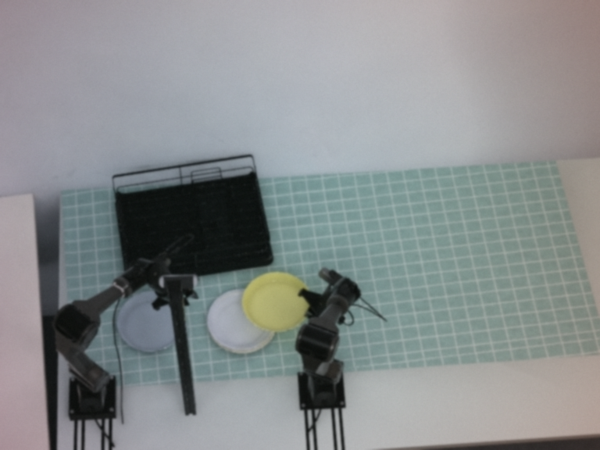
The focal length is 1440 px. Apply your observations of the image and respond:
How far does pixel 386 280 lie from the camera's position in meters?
4.07

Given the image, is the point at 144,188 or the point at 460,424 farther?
the point at 144,188

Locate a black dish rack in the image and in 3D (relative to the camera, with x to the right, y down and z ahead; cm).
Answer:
(205,251), at (-26.1, 7.2, 396.5)

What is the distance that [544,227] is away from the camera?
4.17m

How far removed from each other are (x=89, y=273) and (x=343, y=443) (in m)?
0.88

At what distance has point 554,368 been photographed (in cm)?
392.8

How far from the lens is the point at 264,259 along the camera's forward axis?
160.19 inches

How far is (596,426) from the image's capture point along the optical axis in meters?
3.84

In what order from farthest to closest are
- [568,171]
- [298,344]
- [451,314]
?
[568,171]
[451,314]
[298,344]

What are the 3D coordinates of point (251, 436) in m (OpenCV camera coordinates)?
(-0.127, 0.558, 3.814)

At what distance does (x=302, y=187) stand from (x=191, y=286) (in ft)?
3.08

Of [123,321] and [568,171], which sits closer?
[123,321]

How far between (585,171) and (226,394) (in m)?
1.27

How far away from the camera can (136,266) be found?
11.857 ft

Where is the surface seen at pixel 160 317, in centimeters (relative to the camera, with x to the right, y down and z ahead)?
(-38.6, 25.6, 399.6)

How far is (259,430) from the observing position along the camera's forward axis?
3823 millimetres

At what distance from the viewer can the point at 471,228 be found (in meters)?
4.16

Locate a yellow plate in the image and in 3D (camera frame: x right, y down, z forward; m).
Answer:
(265, 300), at (-0.095, 0.206, 3.955)

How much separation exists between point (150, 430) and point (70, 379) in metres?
0.26
